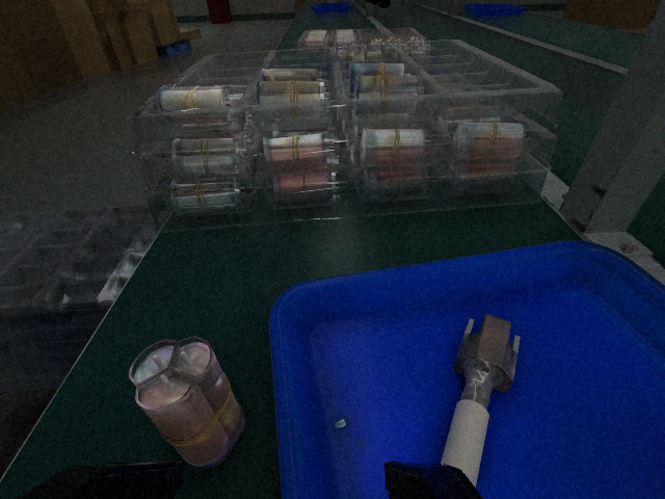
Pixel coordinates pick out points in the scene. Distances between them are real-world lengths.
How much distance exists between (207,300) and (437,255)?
0.195 metres

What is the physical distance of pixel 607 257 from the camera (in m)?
0.238

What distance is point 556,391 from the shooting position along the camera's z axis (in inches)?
7.39

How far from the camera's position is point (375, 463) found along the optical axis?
163 millimetres

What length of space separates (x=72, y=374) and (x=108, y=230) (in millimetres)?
518

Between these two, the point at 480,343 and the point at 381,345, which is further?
the point at 381,345

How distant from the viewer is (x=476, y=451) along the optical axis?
0.152 meters

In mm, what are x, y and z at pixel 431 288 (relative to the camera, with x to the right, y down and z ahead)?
(70, 28, 234)

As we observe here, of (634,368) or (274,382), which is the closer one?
(274,382)

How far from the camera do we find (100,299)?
478mm

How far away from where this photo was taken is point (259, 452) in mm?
173

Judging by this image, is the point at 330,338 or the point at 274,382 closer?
the point at 274,382

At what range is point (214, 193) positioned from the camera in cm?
32.7

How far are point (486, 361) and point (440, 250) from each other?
130 mm

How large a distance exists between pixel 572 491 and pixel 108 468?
19.1 centimetres

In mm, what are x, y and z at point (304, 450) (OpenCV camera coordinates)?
(-12, 91, 149)

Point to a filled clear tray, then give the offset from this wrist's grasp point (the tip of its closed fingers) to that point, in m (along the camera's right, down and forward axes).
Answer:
(491, 157), offset (0.166, -0.144, 0.238)

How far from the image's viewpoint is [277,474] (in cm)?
16.5
